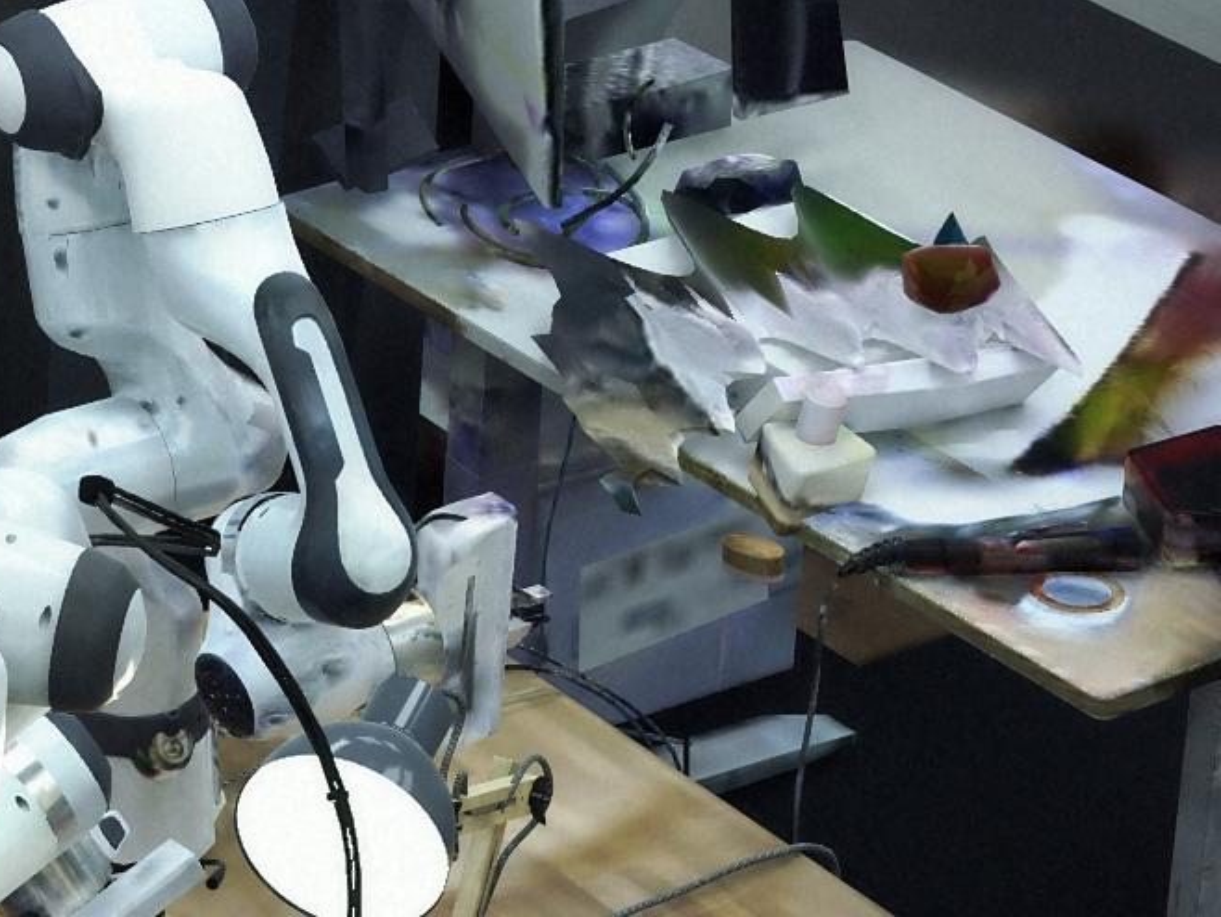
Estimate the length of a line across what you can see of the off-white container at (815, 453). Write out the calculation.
True span ~ 9.9 cm
Edge pixels: (753, 488), (853, 433)
Span in the image = sqrt((853 - 753)**2 + (488 - 433)**2) = 114 px
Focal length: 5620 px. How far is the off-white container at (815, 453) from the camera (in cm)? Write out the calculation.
Depth = focal length * true span / span in the image = 5620 * 9.9 / 114 = 488.1 cm
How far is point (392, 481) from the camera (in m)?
5.910
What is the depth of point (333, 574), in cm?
405.1
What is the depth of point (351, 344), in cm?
578.1
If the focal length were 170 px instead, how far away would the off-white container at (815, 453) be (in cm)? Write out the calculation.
Depth = focal length * true span / span in the image = 170 * 9.9 / 114 = 14.8 cm
